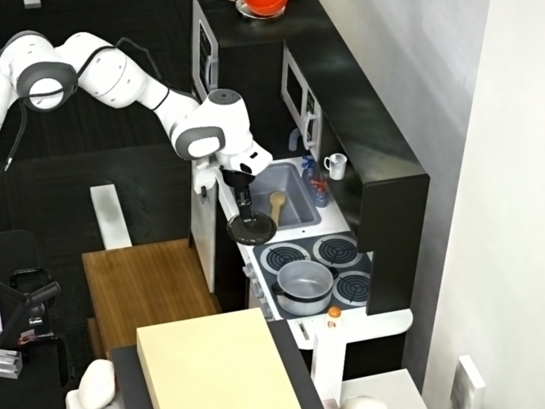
<question>Could you estimate how far the gray pot at [301, 281] is from the camera? (Unit: m)</question>
<answer>2.88 m</answer>
<question>Could you estimate how far the microwave door at [310, 114] is from the camera? (Unit: m)</question>
<answer>2.83 m</answer>
<question>Could you estimate how far the surface at [8, 293] is from the camera? (Unit: m)</question>
<answer>2.41 m</answer>
<question>Could you estimate how far the surface at [238, 284] is from the camera? (Unit: m)</question>
<answer>3.47 m</answer>
<question>Could you estimate how far the surface at [184, 134] is from the camera? (Unit: m)</question>
<answer>2.74 m</answer>
<question>Could you estimate how far the surface at [222, 328] is from the camera? (Unit: m)</question>
<answer>2.05 m</answer>
<question>Is the separation between the surface at [177, 102] and the camera under 1 m? Return a boolean.</question>
<answer>false</answer>
